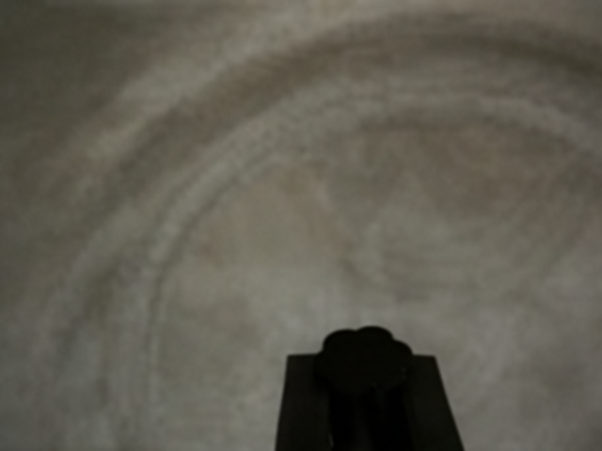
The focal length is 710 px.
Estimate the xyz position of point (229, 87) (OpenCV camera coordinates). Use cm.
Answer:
(-1.6, -3.1, 16.2)

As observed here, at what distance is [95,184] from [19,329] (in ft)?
0.12

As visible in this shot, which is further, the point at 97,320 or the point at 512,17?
the point at 97,320

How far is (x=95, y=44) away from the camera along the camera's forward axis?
10.8 cm

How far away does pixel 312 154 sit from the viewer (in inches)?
7.03

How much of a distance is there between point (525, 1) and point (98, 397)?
0.14 m

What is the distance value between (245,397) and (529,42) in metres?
0.12

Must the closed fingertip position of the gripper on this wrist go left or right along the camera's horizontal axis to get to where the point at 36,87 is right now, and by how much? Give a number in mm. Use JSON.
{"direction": "left", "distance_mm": 50}

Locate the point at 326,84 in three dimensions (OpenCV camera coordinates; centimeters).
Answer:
(0.6, -3.4, 17.0)

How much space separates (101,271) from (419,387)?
0.10 m

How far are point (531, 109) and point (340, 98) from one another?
0.05m

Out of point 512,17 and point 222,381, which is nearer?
point 512,17

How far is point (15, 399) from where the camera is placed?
170mm

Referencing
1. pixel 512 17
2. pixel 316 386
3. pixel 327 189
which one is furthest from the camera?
pixel 327 189

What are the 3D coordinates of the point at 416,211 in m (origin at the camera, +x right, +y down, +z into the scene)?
(0.029, -0.003, 0.182)

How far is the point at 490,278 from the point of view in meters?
0.19

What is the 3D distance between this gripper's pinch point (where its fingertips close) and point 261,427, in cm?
8.2

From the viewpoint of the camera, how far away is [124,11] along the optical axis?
0.10m

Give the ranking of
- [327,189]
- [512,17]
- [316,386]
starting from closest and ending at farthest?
[316,386]
[512,17]
[327,189]

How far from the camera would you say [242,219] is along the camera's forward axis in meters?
0.18

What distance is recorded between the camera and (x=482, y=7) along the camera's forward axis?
14.6cm

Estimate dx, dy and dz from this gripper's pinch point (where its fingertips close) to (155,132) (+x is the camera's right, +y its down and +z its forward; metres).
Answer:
(-0.043, -0.052, 0.037)

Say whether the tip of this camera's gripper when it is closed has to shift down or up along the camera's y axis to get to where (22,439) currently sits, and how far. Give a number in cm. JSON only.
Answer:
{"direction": "down", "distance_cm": 2.0}

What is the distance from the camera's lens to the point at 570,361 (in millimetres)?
192

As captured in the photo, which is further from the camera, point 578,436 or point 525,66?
point 578,436

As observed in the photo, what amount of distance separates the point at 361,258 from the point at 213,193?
0.04m

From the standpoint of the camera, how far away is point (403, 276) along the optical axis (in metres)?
0.19
